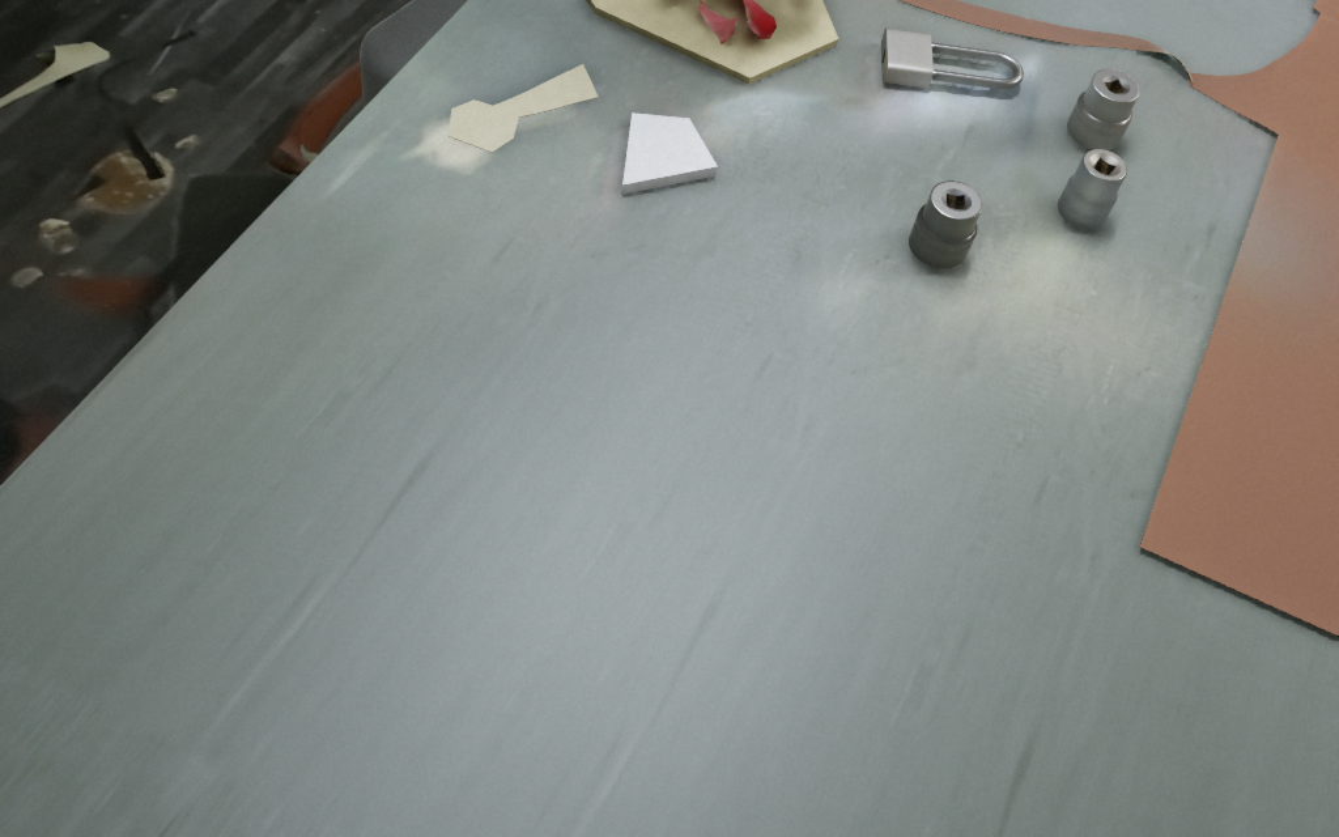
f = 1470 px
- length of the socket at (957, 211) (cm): 5.7
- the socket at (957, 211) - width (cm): 4.0
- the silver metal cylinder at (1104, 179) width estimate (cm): 3.4
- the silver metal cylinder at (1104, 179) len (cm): 5.5
